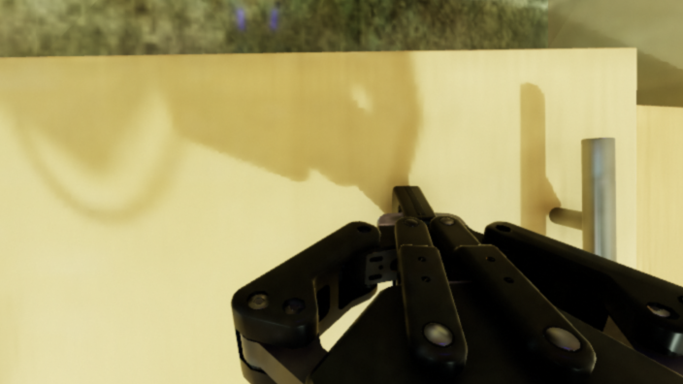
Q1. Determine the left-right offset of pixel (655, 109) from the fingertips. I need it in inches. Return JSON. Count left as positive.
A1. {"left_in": -11.4}

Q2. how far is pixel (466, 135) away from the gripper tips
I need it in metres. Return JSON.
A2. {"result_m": 0.049}

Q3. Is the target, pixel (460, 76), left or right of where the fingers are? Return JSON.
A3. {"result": "right"}

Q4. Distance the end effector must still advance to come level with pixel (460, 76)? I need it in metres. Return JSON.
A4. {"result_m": 0.026}

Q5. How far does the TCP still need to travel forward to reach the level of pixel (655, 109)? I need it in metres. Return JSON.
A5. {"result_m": 0.193}

